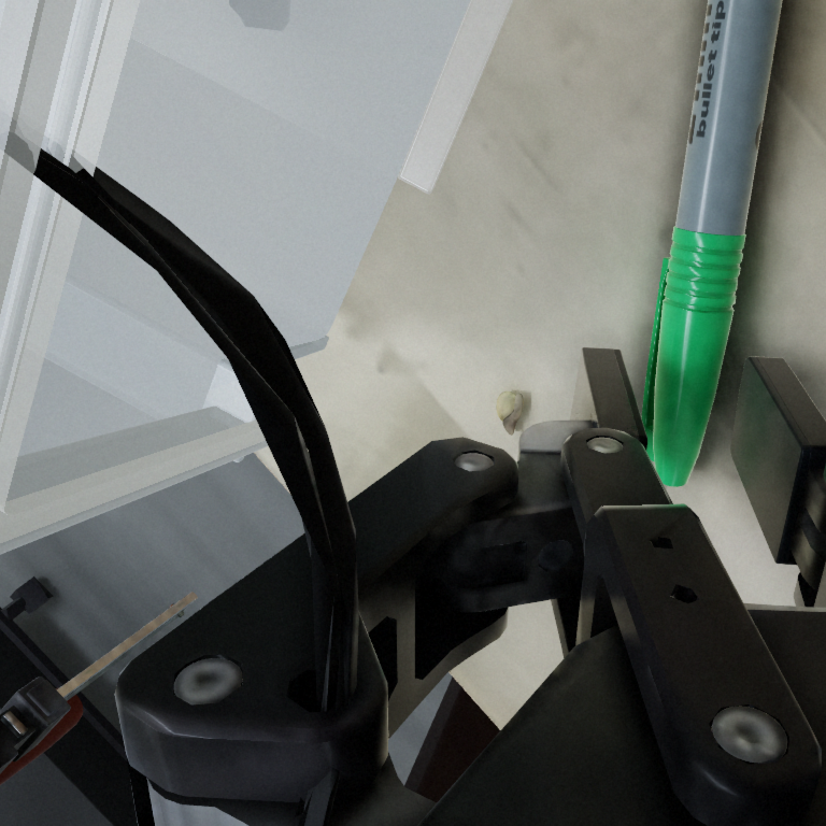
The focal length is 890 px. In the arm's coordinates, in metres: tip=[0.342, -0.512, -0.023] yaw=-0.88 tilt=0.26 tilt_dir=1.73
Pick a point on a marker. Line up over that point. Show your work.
Marker: at (721, 80)
Where the gripper would land: (678, 387)
Error right in the image ≈ 0.001 m
Error up in the image ≈ 0.058 m
Image right, in the arm's axes = (cos(yaw), sin(yaw)) = (cos(-0.88), sin(-0.88)) = (0.637, -0.771)
Image up, in the arm's axes = (-sin(yaw), cos(yaw)) = (0.771, 0.637)
Move = error right × image right + error up × image up = 0.001 × (0.637, -0.771) + 0.058 × (0.771, 0.637) = (0.045, 0.036) m
Goal = tip + move = (0.342, -0.512) + (0.045, 0.036) = (0.387, -0.476) m
Length of the move = √(0.045² + 0.036²) = 0.058 m
Lined up before the move (within 0.02 m)? 0.058 ≥ 0.02, so no
